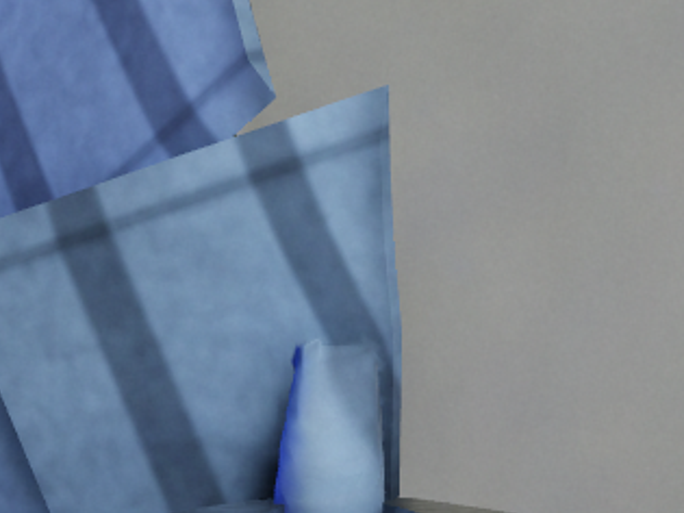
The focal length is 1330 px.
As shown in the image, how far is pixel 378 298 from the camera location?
17.2 centimetres

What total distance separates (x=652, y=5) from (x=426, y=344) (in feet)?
0.996

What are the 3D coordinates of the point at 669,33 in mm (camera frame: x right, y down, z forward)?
(239, -163, 973)

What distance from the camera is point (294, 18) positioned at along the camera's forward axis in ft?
3.813

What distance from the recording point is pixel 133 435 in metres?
0.178

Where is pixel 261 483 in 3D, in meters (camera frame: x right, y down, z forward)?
(-0.011, 0.030, 0.179)

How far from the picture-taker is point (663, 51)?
97.3 centimetres

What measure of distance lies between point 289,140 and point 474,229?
33.83 inches

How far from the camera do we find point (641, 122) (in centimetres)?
97.0

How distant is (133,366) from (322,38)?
0.986m

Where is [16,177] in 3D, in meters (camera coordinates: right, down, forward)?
(-0.047, -0.012, 0.191)

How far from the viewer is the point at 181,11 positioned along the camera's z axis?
0.177 metres

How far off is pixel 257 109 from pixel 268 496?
52 mm

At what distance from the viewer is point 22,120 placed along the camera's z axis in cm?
19.2

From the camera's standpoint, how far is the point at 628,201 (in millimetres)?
962

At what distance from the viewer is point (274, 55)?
3.820ft
